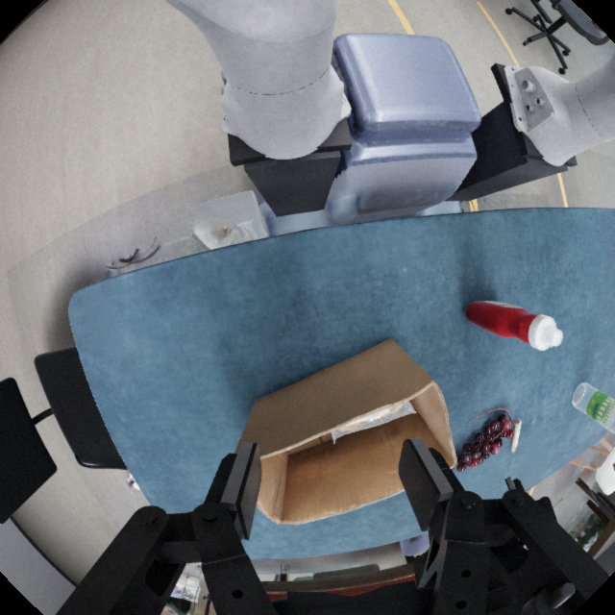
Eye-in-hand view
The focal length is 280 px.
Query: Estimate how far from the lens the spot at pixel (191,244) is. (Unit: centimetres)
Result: About 111.1 cm.
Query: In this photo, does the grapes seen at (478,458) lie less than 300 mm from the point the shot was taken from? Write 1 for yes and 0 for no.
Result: 0
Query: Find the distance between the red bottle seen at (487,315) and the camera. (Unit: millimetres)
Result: Maybe 328 mm.
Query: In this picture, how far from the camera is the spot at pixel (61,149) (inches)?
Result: I'd estimate 39.4 in.
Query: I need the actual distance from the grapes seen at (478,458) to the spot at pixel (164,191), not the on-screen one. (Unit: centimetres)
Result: The distance is about 142.1 cm.
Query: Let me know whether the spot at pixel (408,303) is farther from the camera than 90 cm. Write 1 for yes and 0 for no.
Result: 0
